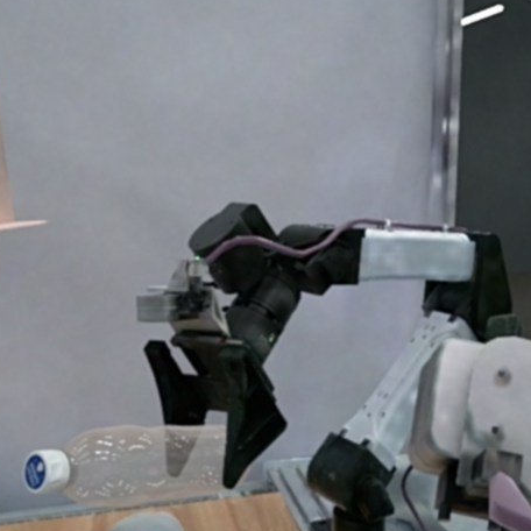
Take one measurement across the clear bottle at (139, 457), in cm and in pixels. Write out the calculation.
True size ≈ 6.0 cm
Edge pixels: (137, 426), (142, 502)
Size in pixels = √((142 - 137)² + (502 - 426)²) = 76 px
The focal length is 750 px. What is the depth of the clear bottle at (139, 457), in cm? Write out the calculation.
Distance = focal length × true size / size in pixels = 750 × 6.0 / 76 = 59.2 cm
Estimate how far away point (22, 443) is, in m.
1.08
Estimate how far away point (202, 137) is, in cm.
105.4
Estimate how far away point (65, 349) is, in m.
1.07
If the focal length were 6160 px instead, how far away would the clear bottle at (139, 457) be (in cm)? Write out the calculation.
Distance = focal length × true size / size in pixels = 6160 × 6.0 / 76 = 486.3 cm
